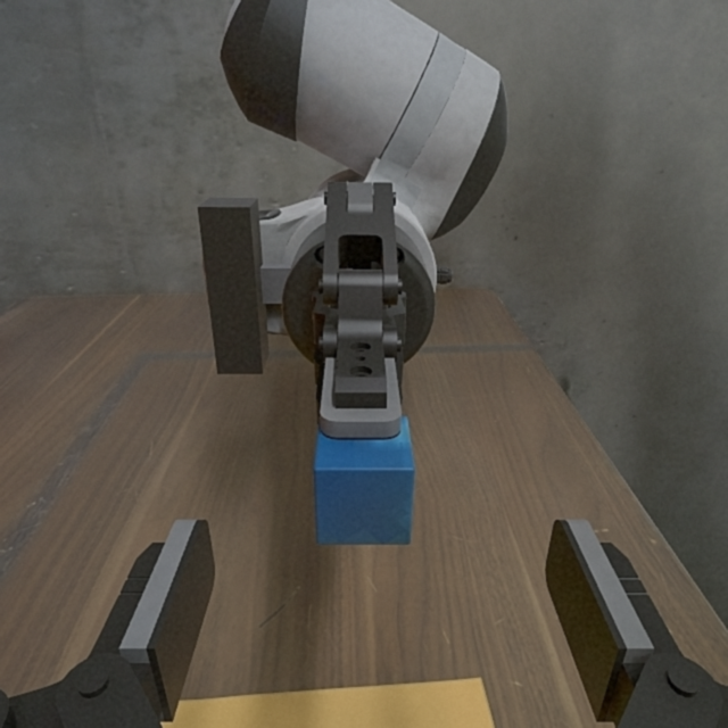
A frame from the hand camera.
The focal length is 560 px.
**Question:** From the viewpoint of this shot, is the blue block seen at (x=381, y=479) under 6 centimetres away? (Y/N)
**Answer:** N

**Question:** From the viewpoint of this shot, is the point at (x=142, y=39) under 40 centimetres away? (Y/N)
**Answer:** N

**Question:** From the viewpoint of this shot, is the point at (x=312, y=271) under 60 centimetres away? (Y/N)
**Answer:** Y

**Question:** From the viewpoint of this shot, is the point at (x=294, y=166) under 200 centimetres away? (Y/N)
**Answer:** Y

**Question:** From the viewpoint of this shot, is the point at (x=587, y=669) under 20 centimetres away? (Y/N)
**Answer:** Y

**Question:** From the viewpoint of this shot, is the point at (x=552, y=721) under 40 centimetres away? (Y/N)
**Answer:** Y

